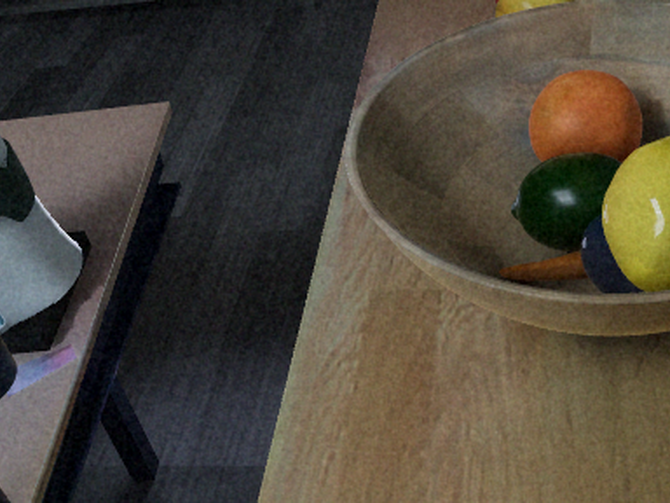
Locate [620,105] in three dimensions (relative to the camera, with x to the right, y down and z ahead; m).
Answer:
(0.187, -0.096, 0.577)

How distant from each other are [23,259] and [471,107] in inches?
17.88

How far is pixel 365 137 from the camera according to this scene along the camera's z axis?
57.8 cm

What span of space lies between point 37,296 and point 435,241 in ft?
1.53

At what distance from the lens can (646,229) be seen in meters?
0.44

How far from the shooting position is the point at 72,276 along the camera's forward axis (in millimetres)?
895

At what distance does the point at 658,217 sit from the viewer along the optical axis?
43.3cm

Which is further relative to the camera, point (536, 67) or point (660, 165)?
point (536, 67)

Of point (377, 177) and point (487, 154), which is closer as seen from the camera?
point (377, 177)

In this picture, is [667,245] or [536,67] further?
[536,67]

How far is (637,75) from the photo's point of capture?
64.0 centimetres

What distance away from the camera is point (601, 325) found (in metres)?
0.44

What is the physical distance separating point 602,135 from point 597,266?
11.1cm

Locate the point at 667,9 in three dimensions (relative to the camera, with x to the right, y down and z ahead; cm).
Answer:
(23.6, -17.2, 62.3)

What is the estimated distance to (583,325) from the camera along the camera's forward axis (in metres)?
0.45

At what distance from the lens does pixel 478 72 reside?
0.65 m

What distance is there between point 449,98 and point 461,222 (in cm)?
10.1
